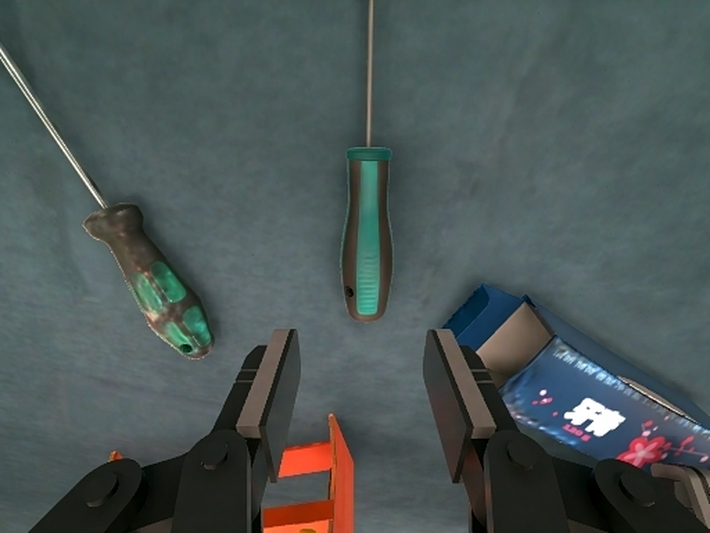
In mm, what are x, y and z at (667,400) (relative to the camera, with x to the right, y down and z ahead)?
(179, 77, 175)

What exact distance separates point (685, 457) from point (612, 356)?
0.072 metres

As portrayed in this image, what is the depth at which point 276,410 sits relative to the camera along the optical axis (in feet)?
0.254

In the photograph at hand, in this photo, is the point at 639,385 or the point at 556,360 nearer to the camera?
the point at 556,360

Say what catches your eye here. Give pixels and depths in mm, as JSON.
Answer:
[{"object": "teal handled screwdriver", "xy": [362, 222], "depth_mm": 130}, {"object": "green handled screwdriver", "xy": [171, 293], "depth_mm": 150}]

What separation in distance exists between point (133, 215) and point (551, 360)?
206mm

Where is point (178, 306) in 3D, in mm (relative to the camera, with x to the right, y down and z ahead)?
(-88, 20, 152)

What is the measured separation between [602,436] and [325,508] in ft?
0.529

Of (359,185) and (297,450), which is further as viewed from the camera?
(297,450)

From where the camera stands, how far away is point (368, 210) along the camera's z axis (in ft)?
0.420

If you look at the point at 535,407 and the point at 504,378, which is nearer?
the point at 535,407

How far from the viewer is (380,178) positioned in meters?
0.124

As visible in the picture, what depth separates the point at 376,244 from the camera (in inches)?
5.19

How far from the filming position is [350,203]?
13.2 centimetres

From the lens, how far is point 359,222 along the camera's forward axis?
13.0 cm

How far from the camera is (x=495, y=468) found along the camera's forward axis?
0.059 meters

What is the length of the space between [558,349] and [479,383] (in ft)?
0.284

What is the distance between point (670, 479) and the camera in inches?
6.44
